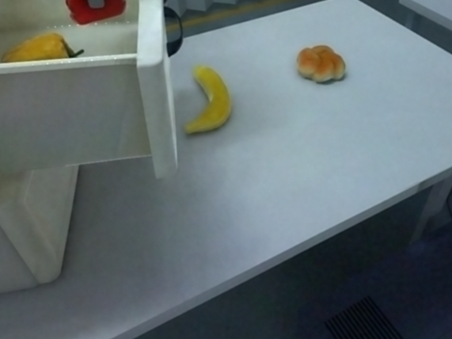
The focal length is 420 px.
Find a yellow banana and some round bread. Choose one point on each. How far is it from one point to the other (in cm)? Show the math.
Yellow banana: at (217, 103), depth ≈ 74.6 cm
Round bread: at (329, 65), depth ≈ 83.5 cm
Difference across the image ≈ 22.9 cm
Depth difference = 83.5 - 74.6 = 8.9 cm
Distance = √(difference across the image² + depth difference²) = √(22.9² + 8.9²) = 24.6 cm
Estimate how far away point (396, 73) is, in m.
0.87
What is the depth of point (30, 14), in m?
0.67
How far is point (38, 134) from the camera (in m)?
0.41
